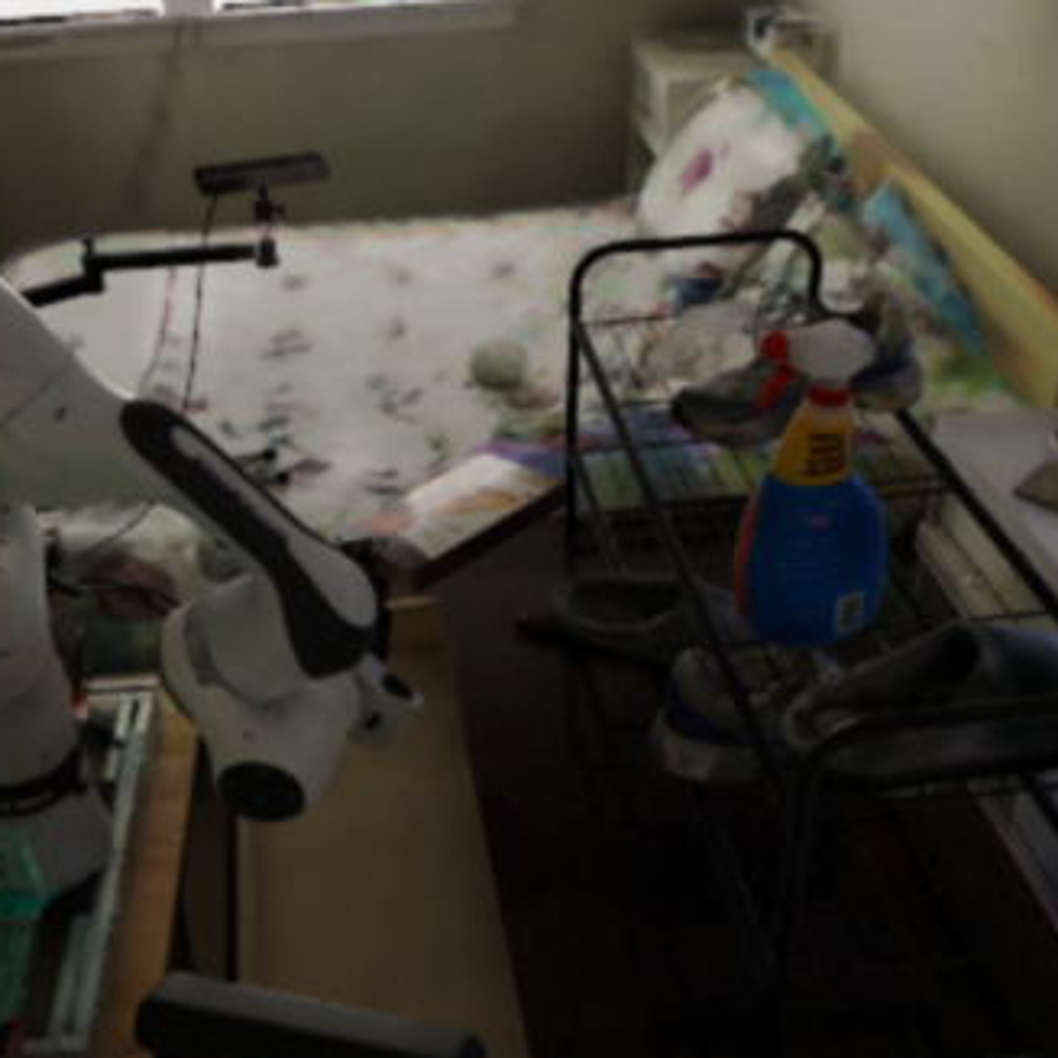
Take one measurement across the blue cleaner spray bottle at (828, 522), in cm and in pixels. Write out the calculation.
Real size ≈ 10.6 cm
Opposite edges: (740, 522), (882, 522)
Size in pixels = 882 − 740 = 142 px
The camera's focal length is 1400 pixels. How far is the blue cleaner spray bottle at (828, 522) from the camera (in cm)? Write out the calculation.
Depth = focal length × real size / size in pixels = 1400 × 10.6 / 142 = 104.5 cm
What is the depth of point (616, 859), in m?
1.340
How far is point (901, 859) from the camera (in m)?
1.324
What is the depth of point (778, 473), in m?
1.078
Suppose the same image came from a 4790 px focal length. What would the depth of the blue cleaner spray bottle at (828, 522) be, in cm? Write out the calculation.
Depth = focal length × real size / size in pixels = 4790 × 10.6 / 142 = 357.6 cm
